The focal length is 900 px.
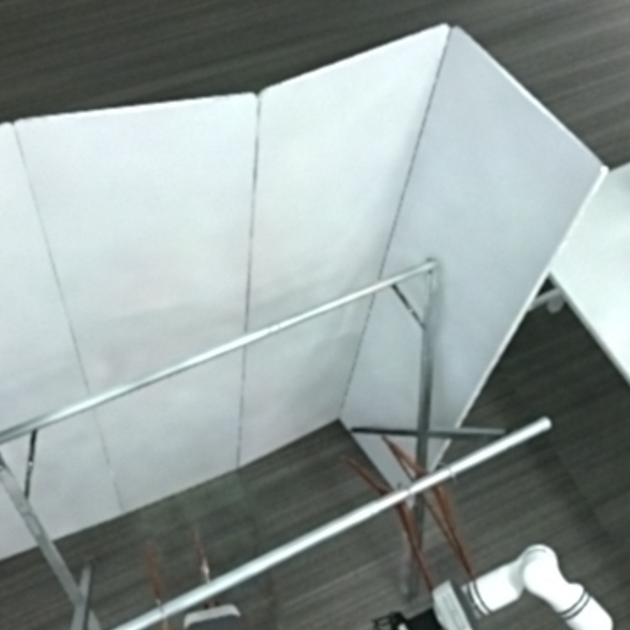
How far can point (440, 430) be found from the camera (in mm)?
2373

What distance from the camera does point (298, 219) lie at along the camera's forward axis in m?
1.963

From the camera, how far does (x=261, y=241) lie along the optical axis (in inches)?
77.07

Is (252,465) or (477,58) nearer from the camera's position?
(477,58)

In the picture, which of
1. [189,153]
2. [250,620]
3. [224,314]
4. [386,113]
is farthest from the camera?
[250,620]

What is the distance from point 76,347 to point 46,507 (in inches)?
33.36

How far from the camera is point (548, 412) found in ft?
10.955

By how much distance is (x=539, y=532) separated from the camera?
3.097 m

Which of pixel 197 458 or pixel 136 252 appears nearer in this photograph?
pixel 136 252

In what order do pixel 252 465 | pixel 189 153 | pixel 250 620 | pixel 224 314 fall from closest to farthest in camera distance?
pixel 189 153 < pixel 224 314 < pixel 250 620 < pixel 252 465

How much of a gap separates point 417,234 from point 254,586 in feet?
4.563

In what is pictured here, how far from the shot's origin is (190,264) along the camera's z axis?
194.2 cm

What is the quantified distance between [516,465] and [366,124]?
70.70 inches

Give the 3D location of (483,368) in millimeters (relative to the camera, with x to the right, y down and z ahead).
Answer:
(413, 132, 2209)

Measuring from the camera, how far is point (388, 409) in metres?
2.829

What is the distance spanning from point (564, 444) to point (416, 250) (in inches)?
55.62

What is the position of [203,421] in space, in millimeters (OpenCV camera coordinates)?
(-331, 316, 2653)

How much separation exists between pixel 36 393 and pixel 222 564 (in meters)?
1.080

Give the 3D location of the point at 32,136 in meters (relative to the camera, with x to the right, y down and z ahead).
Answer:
(-0.470, -0.296, 1.511)

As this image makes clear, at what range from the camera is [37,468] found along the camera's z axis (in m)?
2.465

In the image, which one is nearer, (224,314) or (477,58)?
(477,58)

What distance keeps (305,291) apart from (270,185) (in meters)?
0.511

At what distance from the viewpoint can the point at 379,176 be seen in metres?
2.001
